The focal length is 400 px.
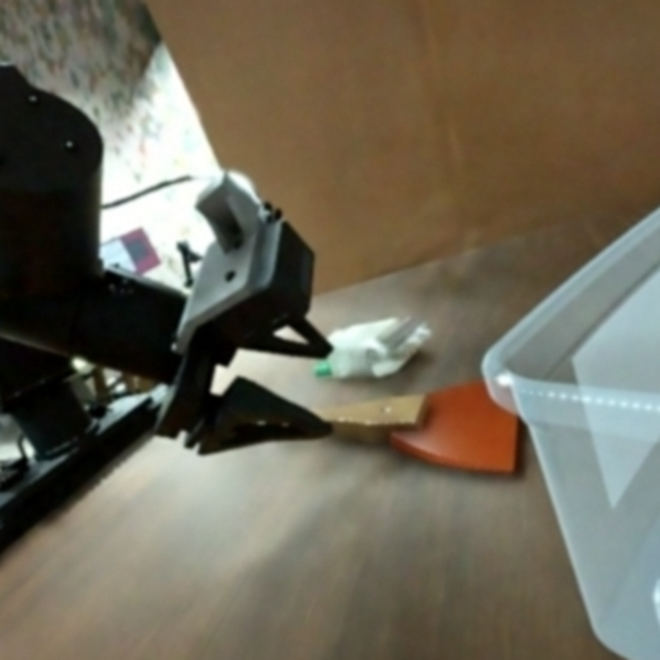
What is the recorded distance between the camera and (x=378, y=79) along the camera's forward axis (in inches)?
26.23

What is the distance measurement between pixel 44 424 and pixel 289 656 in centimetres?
33.2

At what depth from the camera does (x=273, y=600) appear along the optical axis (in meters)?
0.174

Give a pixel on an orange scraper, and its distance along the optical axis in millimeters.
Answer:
(487, 441), 230 millimeters

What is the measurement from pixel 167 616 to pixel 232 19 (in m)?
0.821

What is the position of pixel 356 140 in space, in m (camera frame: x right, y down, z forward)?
(0.032, -0.300, 0.709)

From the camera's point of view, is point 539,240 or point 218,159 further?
point 218,159

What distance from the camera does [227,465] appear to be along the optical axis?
30.7 cm

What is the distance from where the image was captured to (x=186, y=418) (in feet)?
0.654

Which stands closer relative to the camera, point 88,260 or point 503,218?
point 88,260

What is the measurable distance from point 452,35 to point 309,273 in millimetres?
596

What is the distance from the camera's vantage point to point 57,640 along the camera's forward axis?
0.604 ft

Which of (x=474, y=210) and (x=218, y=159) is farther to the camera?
(x=218, y=159)

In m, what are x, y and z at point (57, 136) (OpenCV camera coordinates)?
(-0.100, -0.069, 0.140)

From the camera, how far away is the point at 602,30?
580mm

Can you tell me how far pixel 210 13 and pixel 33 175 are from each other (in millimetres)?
736

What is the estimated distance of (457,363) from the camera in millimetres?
347

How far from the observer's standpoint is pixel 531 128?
0.637 meters
